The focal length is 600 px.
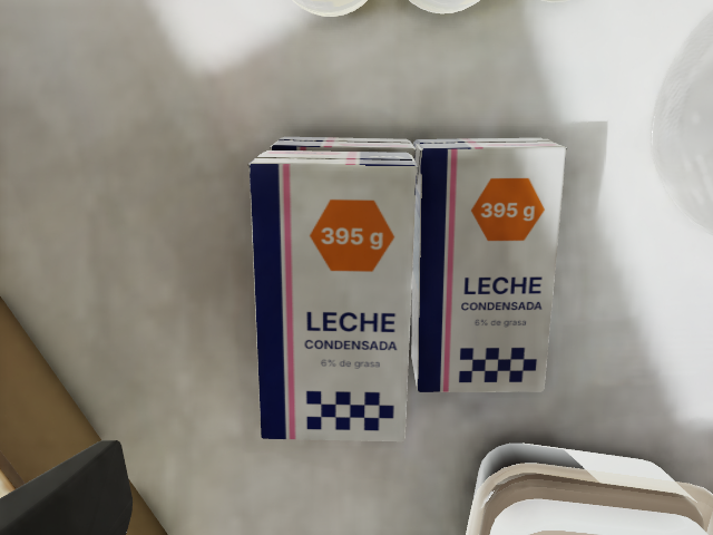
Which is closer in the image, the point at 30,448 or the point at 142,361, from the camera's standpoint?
the point at 30,448

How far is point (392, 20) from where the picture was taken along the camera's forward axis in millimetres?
273

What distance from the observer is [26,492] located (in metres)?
0.072

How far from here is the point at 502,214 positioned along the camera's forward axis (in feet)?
0.854

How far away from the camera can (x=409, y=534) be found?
362mm

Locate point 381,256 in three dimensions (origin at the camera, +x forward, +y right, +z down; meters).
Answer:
(0.227, 0.010, -0.004)

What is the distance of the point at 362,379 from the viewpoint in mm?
243

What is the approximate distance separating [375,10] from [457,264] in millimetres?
122

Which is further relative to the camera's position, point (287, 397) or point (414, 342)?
point (414, 342)

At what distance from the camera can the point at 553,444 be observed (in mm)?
341

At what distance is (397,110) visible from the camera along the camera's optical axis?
28.5cm

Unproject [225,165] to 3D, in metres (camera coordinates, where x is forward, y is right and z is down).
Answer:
(0.295, -0.065, -0.050)

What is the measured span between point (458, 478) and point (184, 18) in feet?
0.938

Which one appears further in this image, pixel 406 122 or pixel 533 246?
pixel 406 122

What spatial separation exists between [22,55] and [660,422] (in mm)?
382

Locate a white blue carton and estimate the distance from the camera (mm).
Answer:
(334, 391), 245 mm

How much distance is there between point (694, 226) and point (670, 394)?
0.095m

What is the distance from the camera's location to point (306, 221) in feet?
0.731
